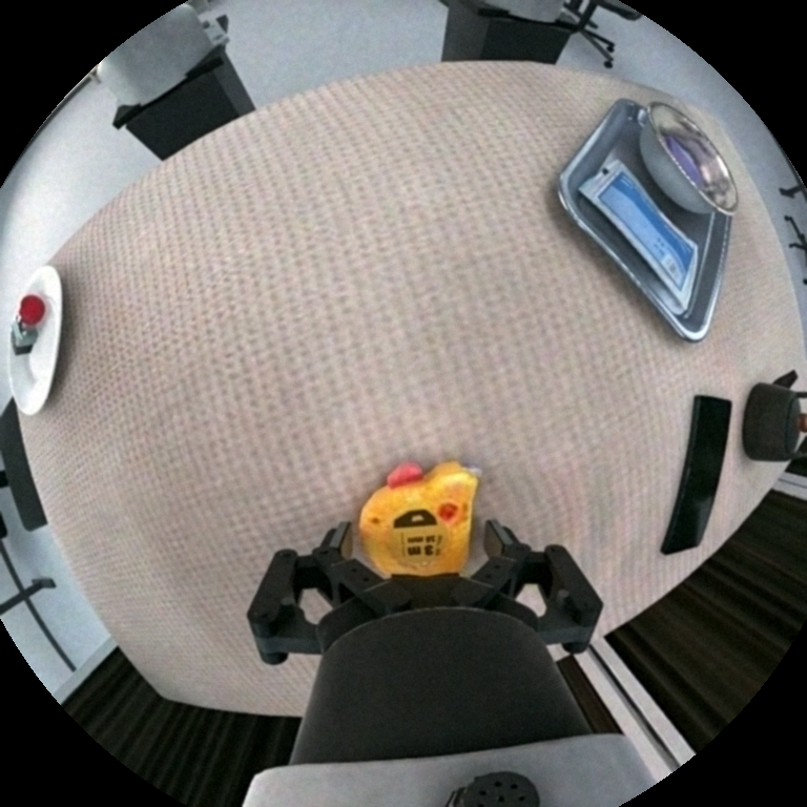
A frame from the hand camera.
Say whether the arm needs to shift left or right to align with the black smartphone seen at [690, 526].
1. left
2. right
2
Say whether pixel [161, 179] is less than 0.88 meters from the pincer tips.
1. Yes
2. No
1
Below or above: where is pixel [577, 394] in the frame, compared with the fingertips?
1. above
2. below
1
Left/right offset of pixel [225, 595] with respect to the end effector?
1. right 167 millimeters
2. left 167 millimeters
2
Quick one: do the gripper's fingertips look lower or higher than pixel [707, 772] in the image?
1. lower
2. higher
2
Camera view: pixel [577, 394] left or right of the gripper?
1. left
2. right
2
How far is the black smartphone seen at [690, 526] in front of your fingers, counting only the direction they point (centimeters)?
0.9 centimeters.
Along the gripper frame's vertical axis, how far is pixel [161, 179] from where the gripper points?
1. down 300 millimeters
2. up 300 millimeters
2
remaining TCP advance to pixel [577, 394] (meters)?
0.014 meters.
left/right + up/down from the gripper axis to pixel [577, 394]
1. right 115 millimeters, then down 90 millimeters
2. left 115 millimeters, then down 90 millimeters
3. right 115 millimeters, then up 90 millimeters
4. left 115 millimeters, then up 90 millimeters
3
